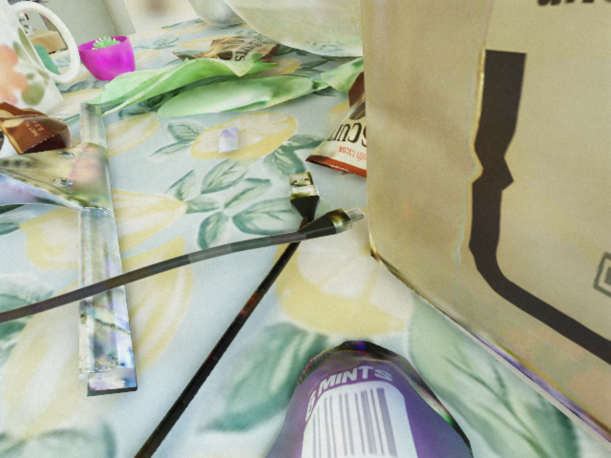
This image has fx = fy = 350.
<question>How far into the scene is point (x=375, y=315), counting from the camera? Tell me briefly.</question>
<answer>Approximately 13.0 cm.</answer>
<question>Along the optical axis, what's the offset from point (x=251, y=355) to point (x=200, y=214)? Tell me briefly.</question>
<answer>6.6 cm more distance.</answer>
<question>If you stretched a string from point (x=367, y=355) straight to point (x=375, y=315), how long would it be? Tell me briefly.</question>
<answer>2.0 cm or so.</answer>
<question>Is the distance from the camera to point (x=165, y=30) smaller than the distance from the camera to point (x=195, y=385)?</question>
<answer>No</answer>
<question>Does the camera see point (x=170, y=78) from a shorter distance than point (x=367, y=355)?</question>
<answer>No</answer>
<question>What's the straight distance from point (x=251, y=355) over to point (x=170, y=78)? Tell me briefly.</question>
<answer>About 25.5 cm apart.</answer>
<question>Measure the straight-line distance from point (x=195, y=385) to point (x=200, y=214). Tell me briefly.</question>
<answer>I get 10.2 cm.</answer>
